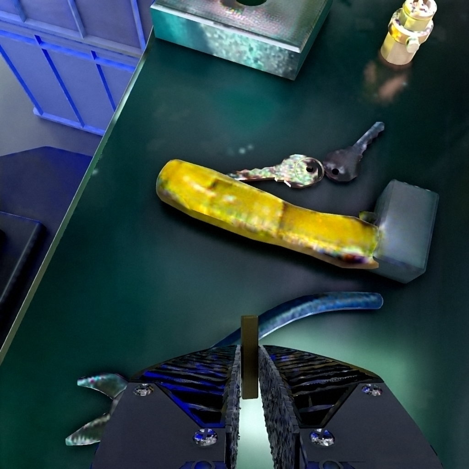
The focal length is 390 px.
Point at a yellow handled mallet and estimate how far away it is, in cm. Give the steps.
Position in the image: (244, 215)
Opposite edges: (160, 171), (431, 239)
Size in pixels = sqrt((431 - 160)^2 + (239 - 171)^2) = 279 px
True size: about 14.3 cm
Depth = focal length * true size / size in pixels = 390 * 14.3 / 279 = 20.0 cm
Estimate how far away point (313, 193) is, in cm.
22.9
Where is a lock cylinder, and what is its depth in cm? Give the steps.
Position in the image: (406, 28)
Opposite edges: (389, 21), (427, 38)
Size in pixels = sqrt((427 - 389)^2 + (38 - 21)^2) = 42 px
True size: about 2.6 cm
Depth = focal length * true size / size in pixels = 390 * 2.6 / 42 = 24.1 cm
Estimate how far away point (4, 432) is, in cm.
17.7
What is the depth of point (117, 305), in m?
0.200
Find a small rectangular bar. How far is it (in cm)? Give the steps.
Position in the image: (249, 326)
Opposite edges: (249, 315), (249, 398)
Size in pixels = 398 - 315 = 83 px
True size: about 3.0 cm
Depth = focal length * true size / size in pixels = 390 * 3.0 / 83 = 14.1 cm
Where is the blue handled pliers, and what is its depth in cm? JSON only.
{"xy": [367, 299], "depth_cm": 19.5}
